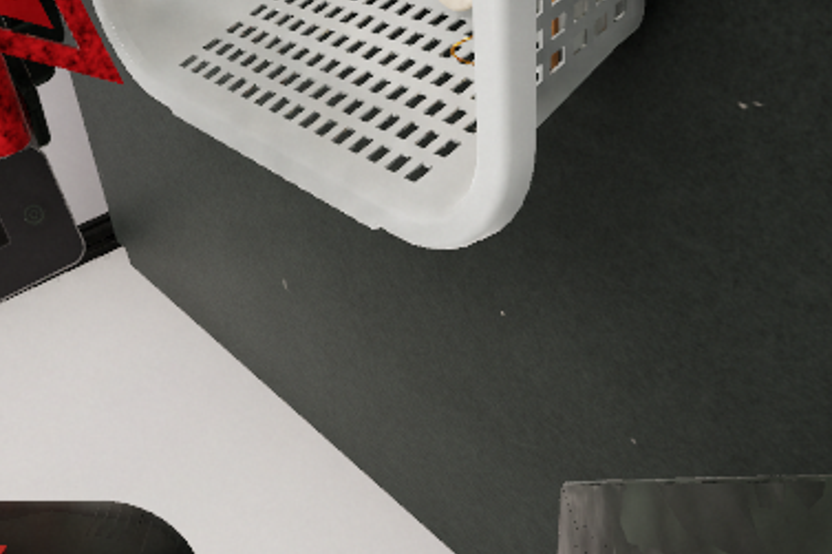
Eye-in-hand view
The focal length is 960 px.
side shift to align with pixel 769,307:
Right: 7.1 inches.
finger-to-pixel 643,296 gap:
11.9 inches.
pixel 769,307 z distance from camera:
13.4 inches.
